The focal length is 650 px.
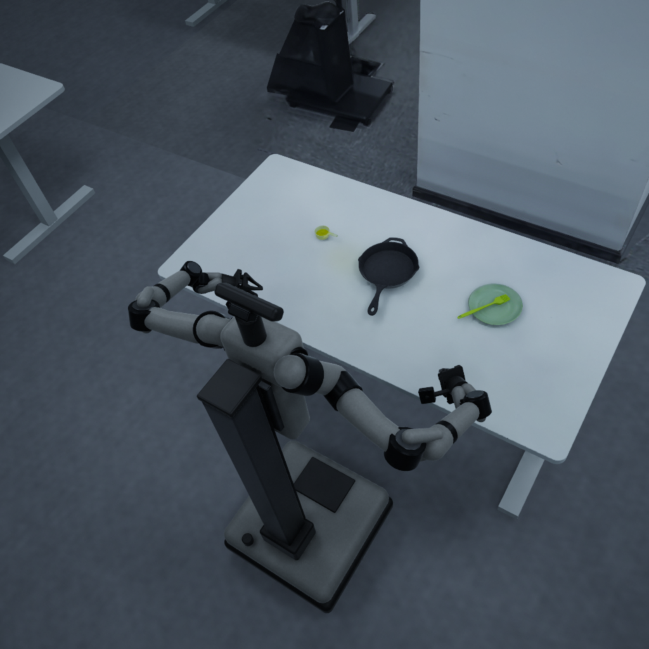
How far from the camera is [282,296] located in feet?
7.840

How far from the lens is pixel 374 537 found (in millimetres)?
2481

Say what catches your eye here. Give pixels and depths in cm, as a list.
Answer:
- black cast iron frying pan [401,259]: 242.9 cm
- green plate [493,313]: 223.6 cm

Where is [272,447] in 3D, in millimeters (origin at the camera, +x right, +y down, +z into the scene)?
(-145, 346, 1834)

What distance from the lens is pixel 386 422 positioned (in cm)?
156.2

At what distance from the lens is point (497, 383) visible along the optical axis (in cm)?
207.5

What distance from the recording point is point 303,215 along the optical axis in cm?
263.4

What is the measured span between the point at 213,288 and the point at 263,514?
76.5 centimetres

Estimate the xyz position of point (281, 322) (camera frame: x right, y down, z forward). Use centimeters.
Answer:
(-15.1, -0.6, 231.5)

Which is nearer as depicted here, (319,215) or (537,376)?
(537,376)

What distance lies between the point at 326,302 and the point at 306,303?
71 mm

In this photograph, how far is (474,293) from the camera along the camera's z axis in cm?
228.5

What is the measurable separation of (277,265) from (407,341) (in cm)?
60.5

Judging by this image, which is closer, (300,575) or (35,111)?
(300,575)

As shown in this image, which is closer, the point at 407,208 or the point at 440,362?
the point at 440,362

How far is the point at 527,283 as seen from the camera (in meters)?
2.303

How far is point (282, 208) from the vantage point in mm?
2673

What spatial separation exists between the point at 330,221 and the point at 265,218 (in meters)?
0.267
